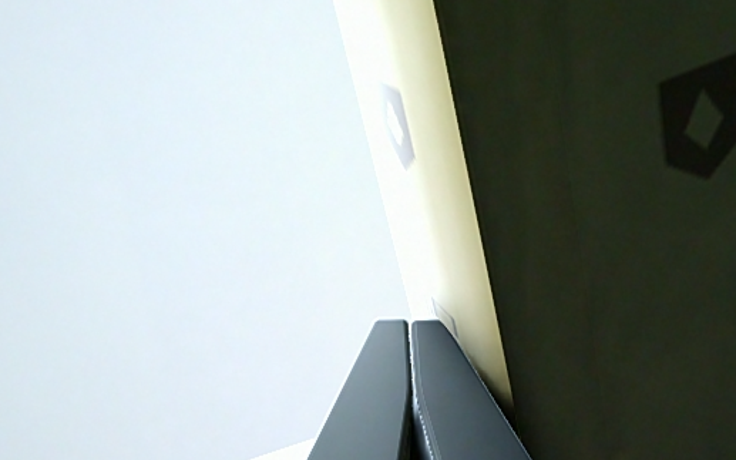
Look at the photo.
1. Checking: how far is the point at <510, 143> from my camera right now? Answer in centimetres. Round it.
~9 centimetres
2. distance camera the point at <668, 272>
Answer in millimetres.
~106 millimetres
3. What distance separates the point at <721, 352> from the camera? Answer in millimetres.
~114 millimetres
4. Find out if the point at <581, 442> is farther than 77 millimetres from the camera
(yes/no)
yes
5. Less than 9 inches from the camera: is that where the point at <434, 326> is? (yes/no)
yes
